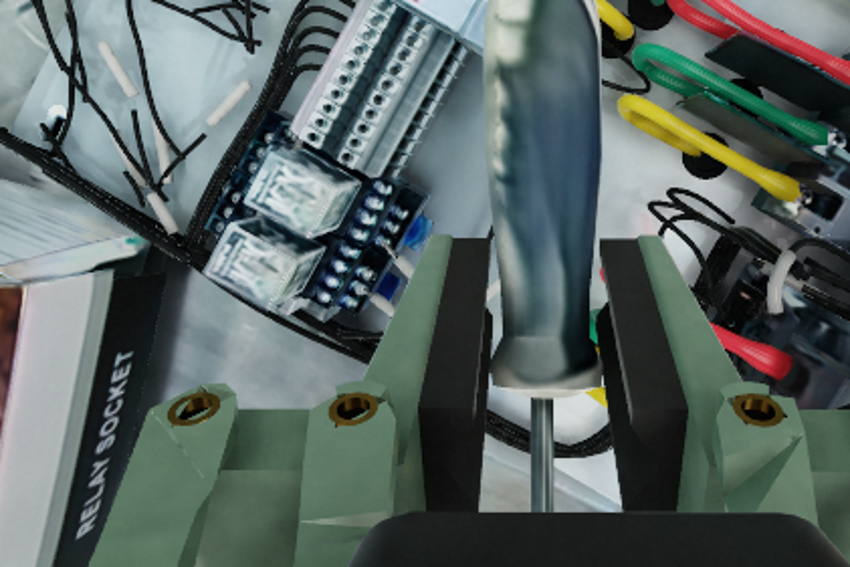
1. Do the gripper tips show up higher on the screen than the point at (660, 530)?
Yes
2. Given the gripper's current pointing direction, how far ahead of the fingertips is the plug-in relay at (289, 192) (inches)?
About 4.0 in
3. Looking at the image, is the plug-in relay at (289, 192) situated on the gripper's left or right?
Left
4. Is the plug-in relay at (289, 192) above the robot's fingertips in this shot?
Yes
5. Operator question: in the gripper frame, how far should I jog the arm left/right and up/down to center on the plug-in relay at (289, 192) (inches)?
Left by 3.4 in, then down by 0.9 in
